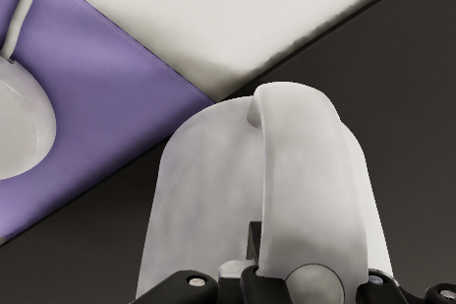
delta to the kettle cord at [11, 35] (gripper frame) = 15.5 cm left, 8.0 cm up, 13.6 cm forward
